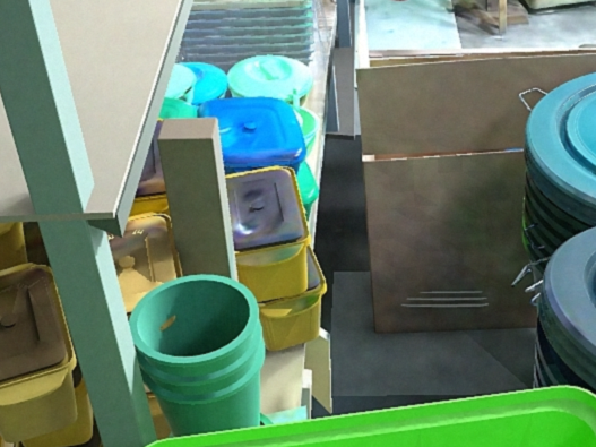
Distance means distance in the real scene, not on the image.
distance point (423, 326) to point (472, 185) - 0.4 metres
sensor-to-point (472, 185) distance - 2.4 metres
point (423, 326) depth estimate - 2.7 metres
